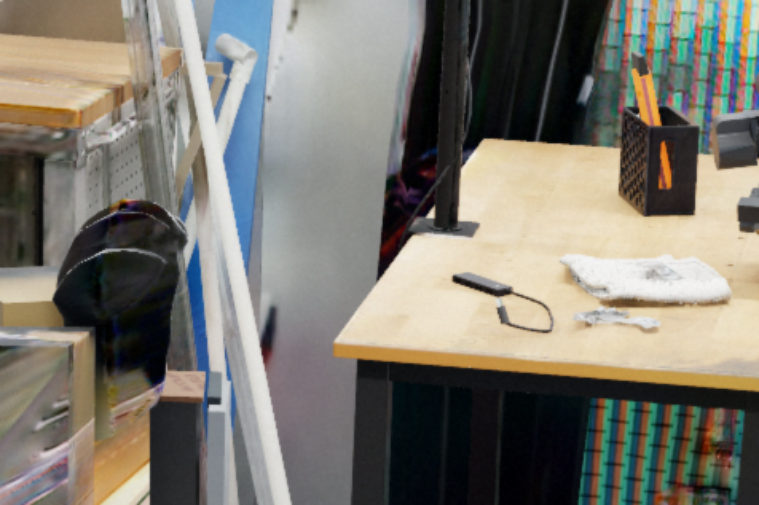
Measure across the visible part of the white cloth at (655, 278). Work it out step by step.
Actual size ≈ 21.5 cm
Edges: (571, 275), (726, 281)
Apparent size = √((726 − 571)² + (281 − 275)²) = 155 px
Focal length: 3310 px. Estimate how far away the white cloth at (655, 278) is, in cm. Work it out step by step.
Distance from the camera = focal length × actual size ÷ apparent size = 3310 × 21.5 ÷ 155 = 459.1 cm
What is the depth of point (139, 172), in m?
5.334
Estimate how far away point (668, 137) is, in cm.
475.1
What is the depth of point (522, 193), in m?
4.889
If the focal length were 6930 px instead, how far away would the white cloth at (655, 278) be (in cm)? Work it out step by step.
Distance from the camera = focal length × actual size ÷ apparent size = 6930 × 21.5 ÷ 155 = 961.3 cm
